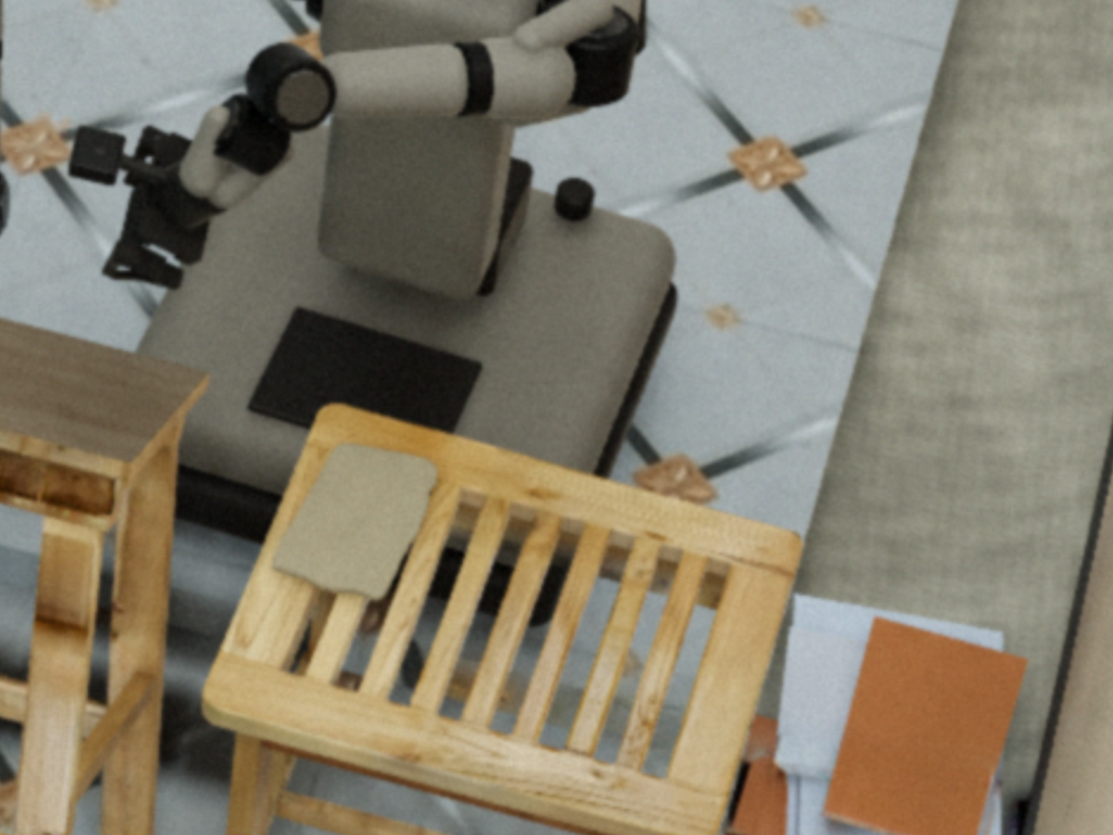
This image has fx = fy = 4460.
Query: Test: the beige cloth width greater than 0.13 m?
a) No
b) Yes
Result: a)
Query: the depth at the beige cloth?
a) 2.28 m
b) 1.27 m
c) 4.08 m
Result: c)
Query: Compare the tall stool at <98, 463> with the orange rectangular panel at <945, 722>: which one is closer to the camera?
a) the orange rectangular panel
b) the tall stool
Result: b)
